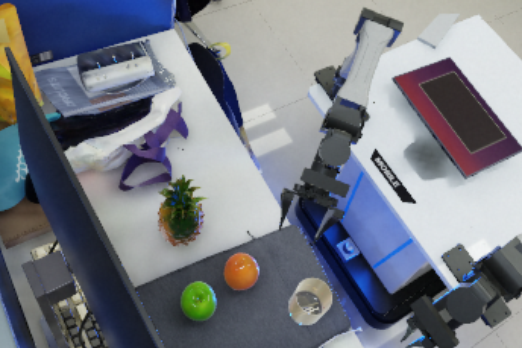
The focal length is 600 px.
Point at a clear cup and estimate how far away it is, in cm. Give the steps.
Position in the image: (311, 295)
Edges: (292, 318), (326, 284)
Size in the image = √((326 − 292)² + (318 − 284)²) = 48 px
True size ≈ 10.2 cm
Distance = focal length × true size / size in the image = 600 × 10.2 / 48 = 127.5 cm
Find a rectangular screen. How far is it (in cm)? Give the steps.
Position in the image: (459, 125)
Edges: (421, 67), (495, 165)
Size in the image = √((495 − 421)² + (165 − 67)²) = 123 px
True size ≈ 35.3 cm
Distance = focal length × true size / size in the image = 600 × 35.3 / 123 = 172.2 cm
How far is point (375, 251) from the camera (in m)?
2.003
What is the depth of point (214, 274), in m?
1.316
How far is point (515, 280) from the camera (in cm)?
97.6
